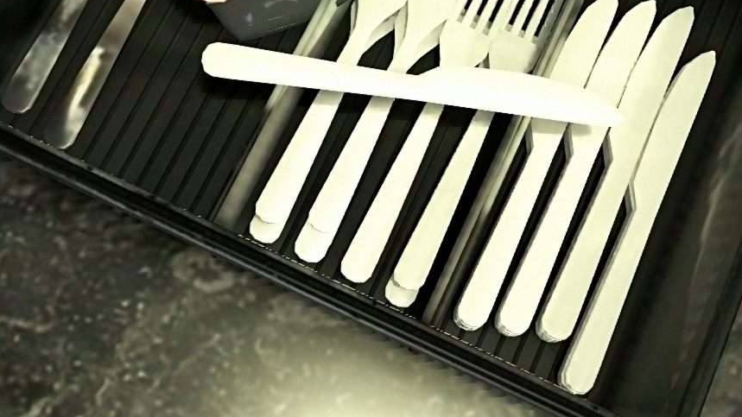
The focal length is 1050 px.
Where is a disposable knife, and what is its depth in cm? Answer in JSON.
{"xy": [654, 161], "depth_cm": 43.5}
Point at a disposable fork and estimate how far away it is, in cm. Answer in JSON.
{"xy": [366, 249], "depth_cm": 41.4}
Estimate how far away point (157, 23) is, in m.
0.441
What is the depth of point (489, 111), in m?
0.431
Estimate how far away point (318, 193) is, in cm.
43.1
